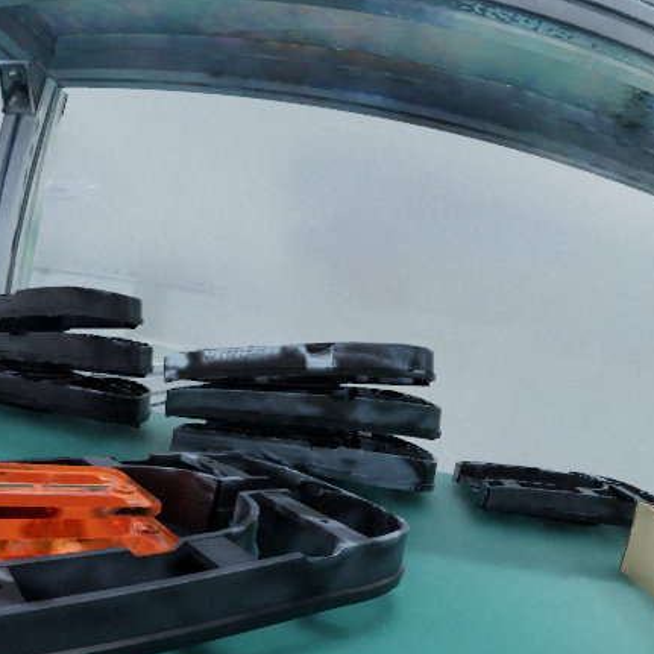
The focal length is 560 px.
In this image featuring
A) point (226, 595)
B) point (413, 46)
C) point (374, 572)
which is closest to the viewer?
point (226, 595)

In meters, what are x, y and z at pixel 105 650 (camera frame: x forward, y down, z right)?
(0.087, 0.060, -0.041)

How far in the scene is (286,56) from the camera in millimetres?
427

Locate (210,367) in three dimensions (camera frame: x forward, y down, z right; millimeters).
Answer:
(301, 22, -64)

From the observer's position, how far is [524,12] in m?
0.27

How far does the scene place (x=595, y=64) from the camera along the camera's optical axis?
11.63 inches

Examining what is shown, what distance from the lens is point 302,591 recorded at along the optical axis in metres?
0.13

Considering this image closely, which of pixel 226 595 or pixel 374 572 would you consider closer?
pixel 226 595

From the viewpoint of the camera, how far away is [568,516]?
0.31 metres

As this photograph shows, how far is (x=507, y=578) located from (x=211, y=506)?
0.13 metres

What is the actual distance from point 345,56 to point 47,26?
0.26 m

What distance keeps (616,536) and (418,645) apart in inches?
9.85

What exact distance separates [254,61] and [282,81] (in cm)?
3.3

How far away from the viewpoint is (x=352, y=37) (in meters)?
0.41

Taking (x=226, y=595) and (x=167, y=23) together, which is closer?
(x=226, y=595)

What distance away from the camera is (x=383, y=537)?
0.491ft

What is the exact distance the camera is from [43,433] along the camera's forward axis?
0.29 meters
